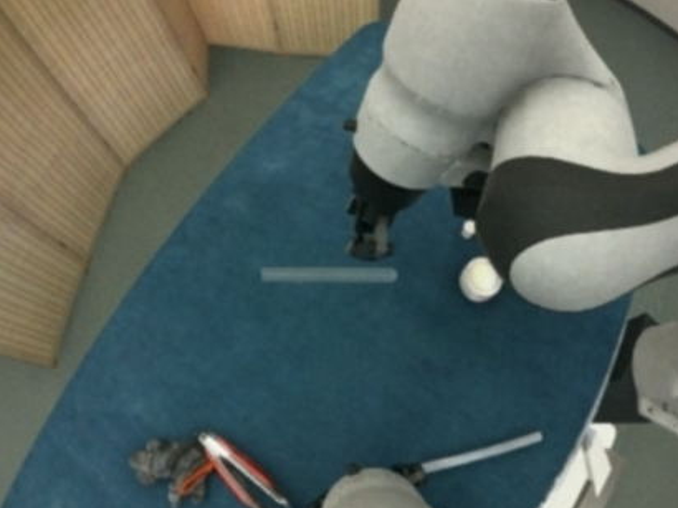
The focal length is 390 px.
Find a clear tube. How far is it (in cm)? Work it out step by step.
Pixel: (270, 275)
Edge pixels: (261, 275), (396, 275)
Span in the image = 396 - 261 = 135 px
Physical span ≈ 19.7 cm
Distance from the camera = focal length · physical span / span in the image = 390 · 19.7 / 135 = 56.9 cm
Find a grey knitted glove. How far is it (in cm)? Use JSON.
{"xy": [157, 457], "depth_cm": 51.5}
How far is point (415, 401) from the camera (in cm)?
50.6
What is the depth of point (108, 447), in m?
0.552
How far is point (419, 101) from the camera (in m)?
0.196
